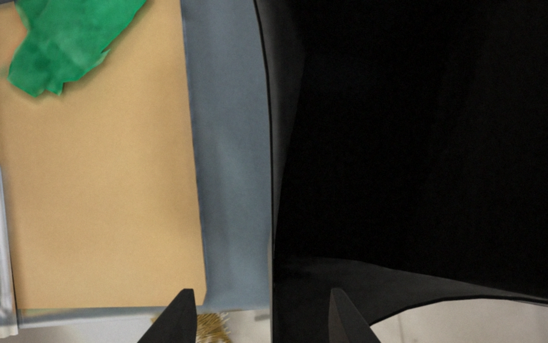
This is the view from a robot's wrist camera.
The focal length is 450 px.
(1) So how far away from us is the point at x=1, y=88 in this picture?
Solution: 22.3 inches
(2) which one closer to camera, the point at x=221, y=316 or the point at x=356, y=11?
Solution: the point at x=356, y=11
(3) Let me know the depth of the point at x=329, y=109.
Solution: 19.4 inches
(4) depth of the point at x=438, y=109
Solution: 16.6 inches
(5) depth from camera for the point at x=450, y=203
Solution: 13.7 inches
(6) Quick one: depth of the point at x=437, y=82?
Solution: 18.5 inches
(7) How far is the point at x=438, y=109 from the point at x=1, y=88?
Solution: 20.3 inches
